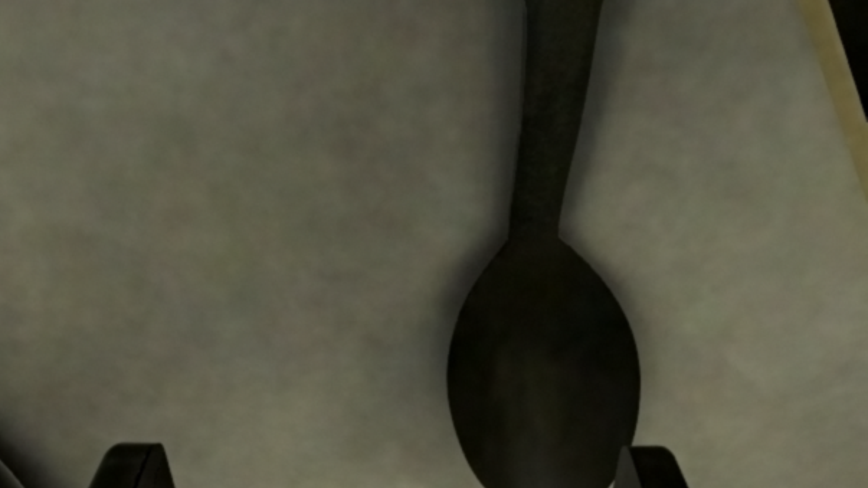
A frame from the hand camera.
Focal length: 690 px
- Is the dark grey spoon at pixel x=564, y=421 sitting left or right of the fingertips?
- right
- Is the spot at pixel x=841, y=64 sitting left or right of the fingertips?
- right
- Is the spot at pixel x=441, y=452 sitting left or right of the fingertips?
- right
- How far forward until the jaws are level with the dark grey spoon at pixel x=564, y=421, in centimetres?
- roughly 10.3 centimetres
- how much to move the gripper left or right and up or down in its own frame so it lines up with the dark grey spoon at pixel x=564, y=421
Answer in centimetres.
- 5.9 centimetres to the right, 9.6 centimetres down
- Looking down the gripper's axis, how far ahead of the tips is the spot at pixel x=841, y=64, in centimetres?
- roughly 11.8 centimetres
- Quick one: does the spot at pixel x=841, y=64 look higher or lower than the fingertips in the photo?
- higher
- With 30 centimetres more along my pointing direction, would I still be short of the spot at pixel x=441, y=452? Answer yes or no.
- no
